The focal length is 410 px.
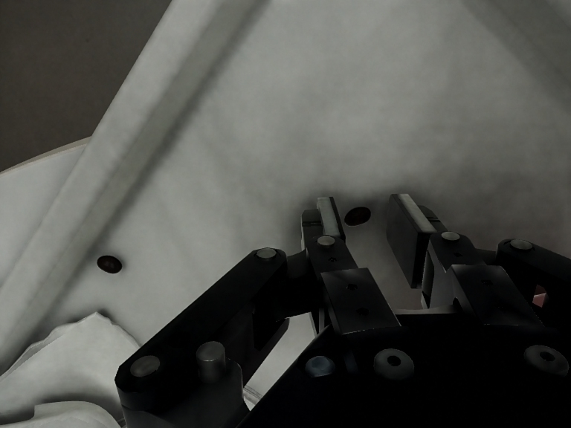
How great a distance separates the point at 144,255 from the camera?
18.5 centimetres

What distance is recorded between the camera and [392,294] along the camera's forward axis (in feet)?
0.64

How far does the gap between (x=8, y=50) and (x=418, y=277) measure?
3.209 ft

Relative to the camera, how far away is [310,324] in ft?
0.66

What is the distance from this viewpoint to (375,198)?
0.17 m

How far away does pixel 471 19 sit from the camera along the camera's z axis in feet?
0.48

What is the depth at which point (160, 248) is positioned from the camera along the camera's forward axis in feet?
0.60

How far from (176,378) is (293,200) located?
0.345ft

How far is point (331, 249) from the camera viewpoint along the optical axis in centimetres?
12.1

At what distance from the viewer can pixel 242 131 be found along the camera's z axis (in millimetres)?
163

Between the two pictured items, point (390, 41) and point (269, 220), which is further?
point (269, 220)

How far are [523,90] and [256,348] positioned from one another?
138 mm

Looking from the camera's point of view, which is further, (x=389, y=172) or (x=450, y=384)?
(x=389, y=172)

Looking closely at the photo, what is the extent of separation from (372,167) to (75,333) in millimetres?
157

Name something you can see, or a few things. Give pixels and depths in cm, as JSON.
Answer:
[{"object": "black oval disc", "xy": [360, 214], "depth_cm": 17.3}]

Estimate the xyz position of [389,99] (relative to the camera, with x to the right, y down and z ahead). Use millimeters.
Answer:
(40, -44, 158)

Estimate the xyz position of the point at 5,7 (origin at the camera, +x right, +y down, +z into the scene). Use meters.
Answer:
(-0.543, -0.401, 0.792)
